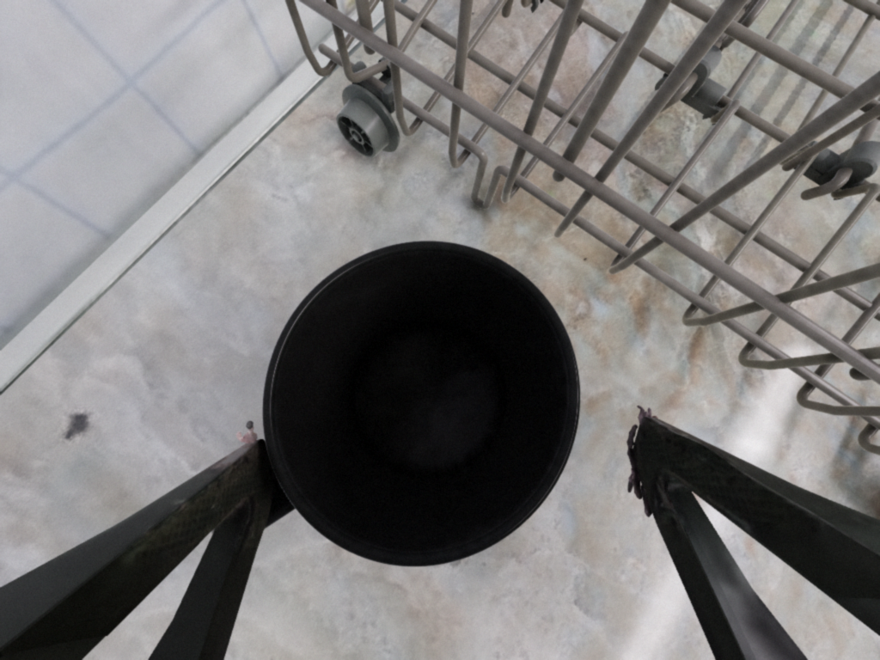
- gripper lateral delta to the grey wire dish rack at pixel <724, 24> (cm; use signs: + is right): 5.2
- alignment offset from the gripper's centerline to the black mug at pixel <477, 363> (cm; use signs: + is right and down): [1.7, 2.5]
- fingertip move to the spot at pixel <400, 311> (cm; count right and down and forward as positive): [-2.0, -0.8, 7.0]
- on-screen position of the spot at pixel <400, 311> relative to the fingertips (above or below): above
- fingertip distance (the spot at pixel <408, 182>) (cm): 16.6
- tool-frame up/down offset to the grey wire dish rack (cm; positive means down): -9.3
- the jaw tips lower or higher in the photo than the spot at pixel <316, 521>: higher
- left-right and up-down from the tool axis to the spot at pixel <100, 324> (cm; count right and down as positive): [-18.2, 1.2]
